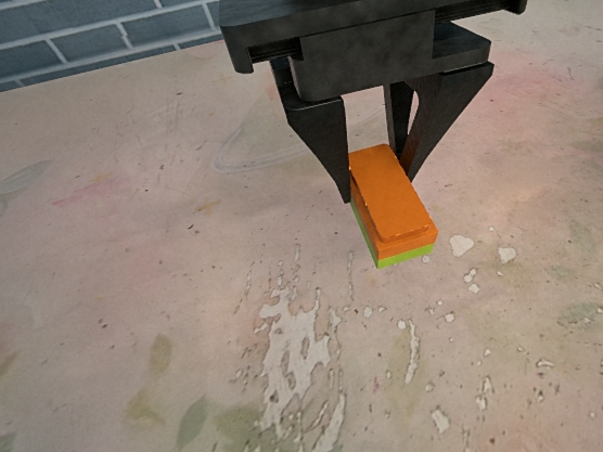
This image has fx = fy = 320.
Prompt: Distance from the surface at (30, 449) to the surface at (281, 410) in meters? Just the number.
Response: 0.157

Prompt: Distance from the surface at (222, 438) to the surface at (593, 252) in meters? Just the number.
Response: 0.294

Prompt: Distance from the surface at (599, 154) to the surface at (88, 206) in meters? Just the number.
Response: 0.496

Prompt: Please report the distance between the lens and the surface at (88, 206). Answer in meters. Just the number.
Response: 0.345

Prompt: The surface at (281, 410) — depth in meters? Just the number.
Response: 0.206

